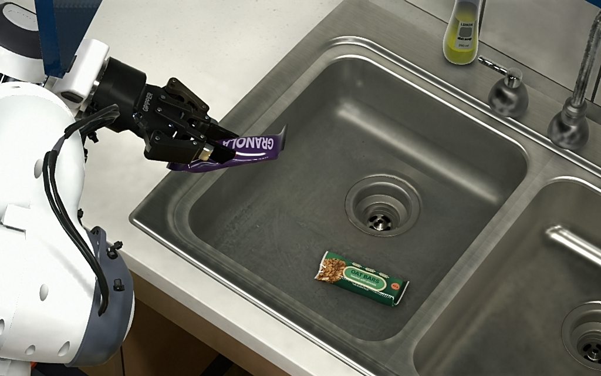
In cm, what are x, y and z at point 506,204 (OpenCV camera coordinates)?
(29.2, 2.3, 216.7)

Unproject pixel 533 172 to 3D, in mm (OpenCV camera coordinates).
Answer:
(335, -22, 2203)

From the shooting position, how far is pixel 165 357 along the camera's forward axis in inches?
104.06

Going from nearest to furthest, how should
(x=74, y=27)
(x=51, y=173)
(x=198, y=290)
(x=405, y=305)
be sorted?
(x=51, y=173) < (x=74, y=27) < (x=198, y=290) < (x=405, y=305)

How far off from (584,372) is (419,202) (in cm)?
36.4

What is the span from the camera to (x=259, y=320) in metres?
2.03

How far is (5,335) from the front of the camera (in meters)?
1.26

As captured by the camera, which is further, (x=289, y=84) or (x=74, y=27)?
(x=289, y=84)

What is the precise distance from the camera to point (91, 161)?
217.8 cm

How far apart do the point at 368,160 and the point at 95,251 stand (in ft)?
3.60

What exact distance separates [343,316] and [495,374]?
9.02 inches

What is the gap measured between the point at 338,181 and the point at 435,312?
1.166 feet

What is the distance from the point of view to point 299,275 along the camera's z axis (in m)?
2.23

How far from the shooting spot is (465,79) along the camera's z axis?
7.517 ft

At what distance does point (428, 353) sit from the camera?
2.10m

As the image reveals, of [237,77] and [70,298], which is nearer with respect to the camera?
[70,298]

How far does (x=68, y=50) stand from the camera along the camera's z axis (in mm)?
1514
